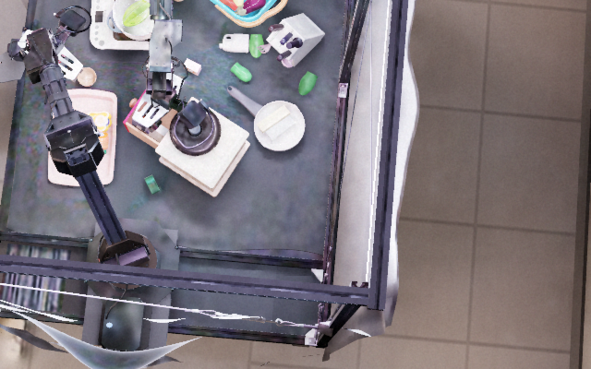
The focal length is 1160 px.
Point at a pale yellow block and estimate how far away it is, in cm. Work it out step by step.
Location: (276, 114)
Endpoints: (259, 128), (287, 109)
Apparent size = √((287 − 259)² + (128 − 109)²) = 34 px
Real size ≈ 7.7 cm
Distance from the camera = focal length × real size ÷ apparent size = 1160 × 7.7 ÷ 34 = 262.7 cm
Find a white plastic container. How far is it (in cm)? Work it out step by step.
Location: (235, 40)
Endpoints: (222, 43), (248, 43)
Apparent size = 248 − 222 = 26 px
Real size ≈ 5.9 cm
Distance from the camera = focal length × real size ÷ apparent size = 1160 × 5.9 ÷ 26 = 263.2 cm
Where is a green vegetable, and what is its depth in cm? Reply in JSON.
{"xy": [132, 19], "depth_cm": 264.0}
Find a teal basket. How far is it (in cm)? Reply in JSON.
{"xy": [248, 21], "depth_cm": 259.1}
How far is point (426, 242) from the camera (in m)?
3.406
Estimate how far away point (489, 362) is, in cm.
335.0
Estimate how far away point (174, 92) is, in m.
2.482
